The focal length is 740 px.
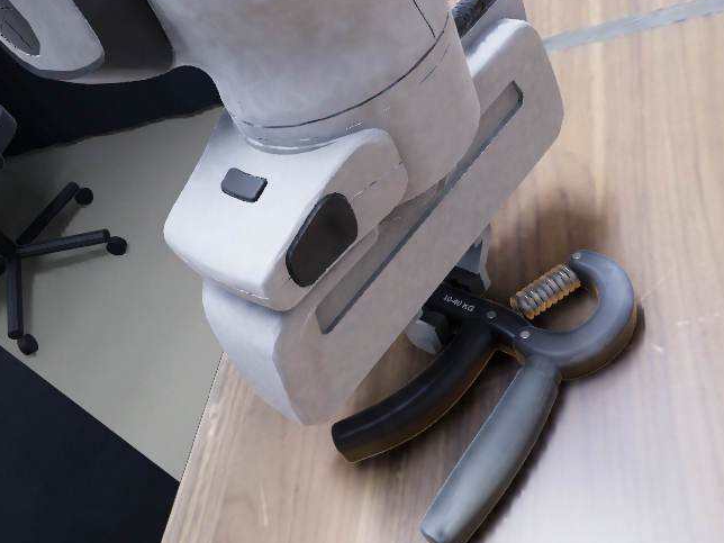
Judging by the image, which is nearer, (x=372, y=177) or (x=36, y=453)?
(x=372, y=177)

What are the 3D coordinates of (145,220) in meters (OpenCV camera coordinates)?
(-0.647, -0.151, 2.185)

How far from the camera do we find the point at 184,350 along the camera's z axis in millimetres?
1761

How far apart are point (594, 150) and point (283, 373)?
9.77 inches

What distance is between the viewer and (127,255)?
2.107 m

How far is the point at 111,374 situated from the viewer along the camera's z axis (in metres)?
1.808

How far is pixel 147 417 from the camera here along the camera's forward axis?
166.8 centimetres

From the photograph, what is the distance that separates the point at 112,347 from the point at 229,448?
158.9 centimetres

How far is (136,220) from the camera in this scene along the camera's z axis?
220.4 cm

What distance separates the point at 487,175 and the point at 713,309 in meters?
0.118

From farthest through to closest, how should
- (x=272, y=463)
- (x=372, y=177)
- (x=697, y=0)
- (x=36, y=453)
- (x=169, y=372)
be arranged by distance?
(x=169, y=372), (x=36, y=453), (x=697, y=0), (x=272, y=463), (x=372, y=177)

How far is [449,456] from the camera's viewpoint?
0.340 m

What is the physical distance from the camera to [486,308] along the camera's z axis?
0.358 metres

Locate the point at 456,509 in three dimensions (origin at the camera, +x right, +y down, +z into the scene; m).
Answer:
(0.038, 0.096, 0.297)

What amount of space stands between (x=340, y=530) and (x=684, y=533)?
0.144 meters

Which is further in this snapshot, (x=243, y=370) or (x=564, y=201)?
(x=564, y=201)

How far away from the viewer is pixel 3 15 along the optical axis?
0.830ft
